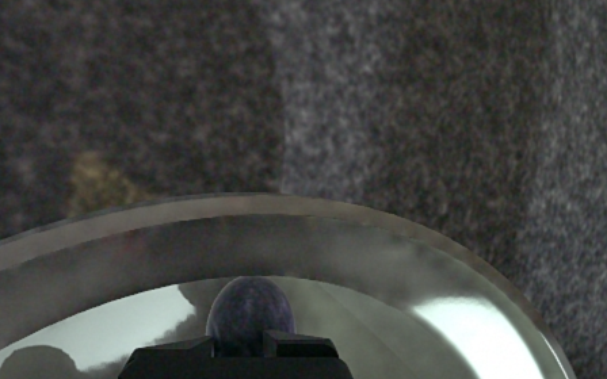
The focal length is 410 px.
<question>which is deeper the point at x=545, y=316 or the point at x=443, y=367</question>
<answer>The point at x=545, y=316</answer>
<question>The point at x=501, y=180 vs the point at x=274, y=321: is the first one nearer the camera? (yes/no)</question>
<answer>No</answer>
<question>What is the direct line distance between the point at x=443, y=367 and the point at x=501, y=180? Round it.</question>
<answer>~24 cm</answer>
<question>Distance of the point at x=73, y=57 from the lens? Round it.</question>
<answer>~20 cm</answer>
<question>From the point at x=274, y=321, how far is the point at x=584, y=14? Round it.</question>
<answer>~38 cm</answer>
